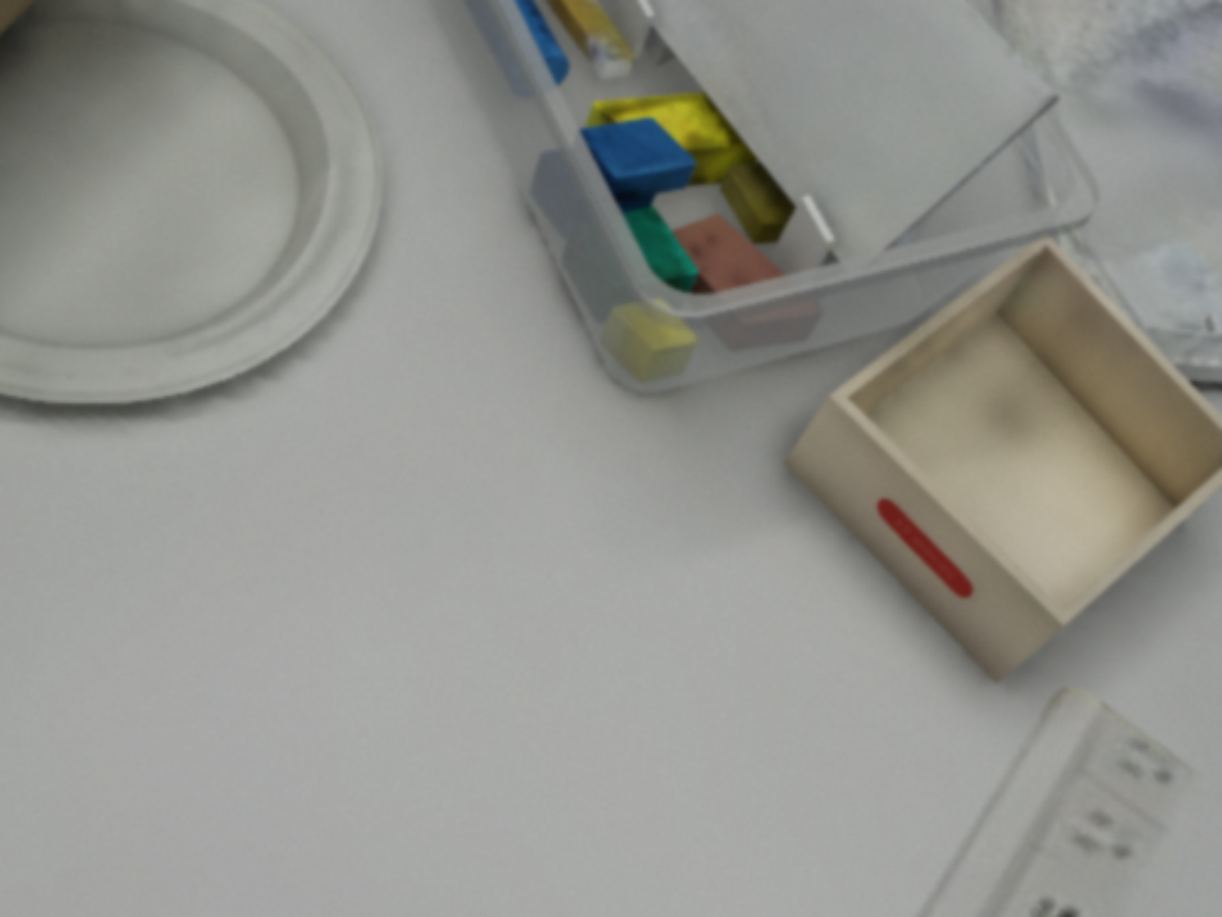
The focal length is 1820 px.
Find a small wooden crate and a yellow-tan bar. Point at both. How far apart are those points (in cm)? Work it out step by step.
Small wooden crate: at (1085, 438), depth ≈ 80.9 cm
Yellow-tan bar: at (603, 47), depth ≈ 84.2 cm
Offset in the image plane ≈ 28.1 cm
Depth offset = 84.2 - 80.9 = 3.3 cm
Total distance = √(offset in the image plane² + depth offset²) = √(28.1² + 3.3²) = 28.3 cm
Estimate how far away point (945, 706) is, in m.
0.727
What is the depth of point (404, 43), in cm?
83.4
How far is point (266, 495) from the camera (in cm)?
70.0
